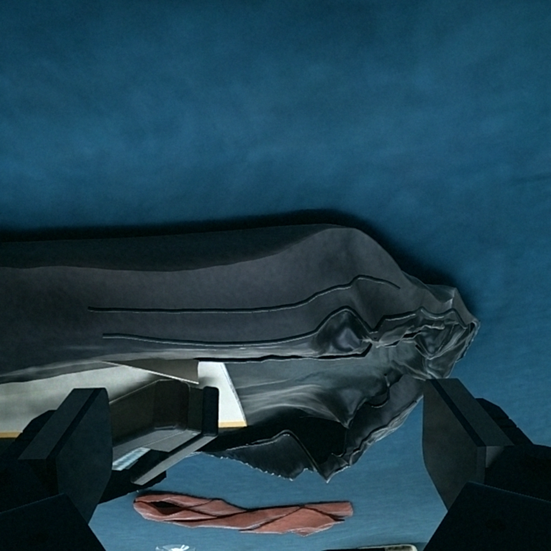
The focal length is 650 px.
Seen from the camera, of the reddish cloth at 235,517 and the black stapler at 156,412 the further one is the reddish cloth.
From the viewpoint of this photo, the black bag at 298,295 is 10.3 inches away.
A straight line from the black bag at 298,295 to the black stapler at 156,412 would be 4.6 inches long.
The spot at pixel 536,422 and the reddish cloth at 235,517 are 13.3 inches apart.
